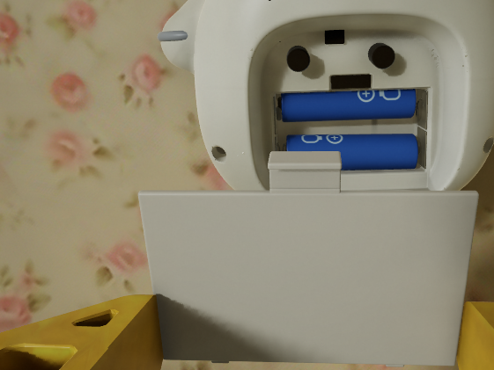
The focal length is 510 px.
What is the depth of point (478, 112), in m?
0.17
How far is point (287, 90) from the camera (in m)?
0.18
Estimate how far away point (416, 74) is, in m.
0.18
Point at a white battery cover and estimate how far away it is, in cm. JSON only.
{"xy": [361, 265], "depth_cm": 8.8}
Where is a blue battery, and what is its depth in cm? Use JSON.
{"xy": [305, 112], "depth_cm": 18.4}
